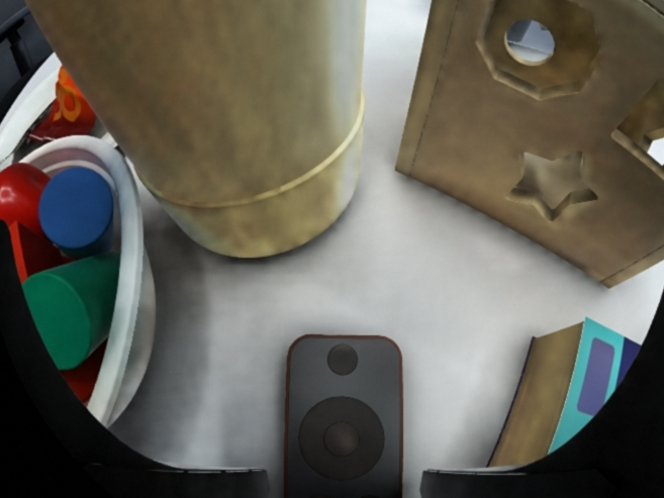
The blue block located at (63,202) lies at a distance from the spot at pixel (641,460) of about 0.143 meters.
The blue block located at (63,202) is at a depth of 0.082 meters.
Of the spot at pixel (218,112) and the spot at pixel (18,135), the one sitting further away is the spot at pixel (18,135).
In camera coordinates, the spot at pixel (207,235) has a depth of 0.124 meters.
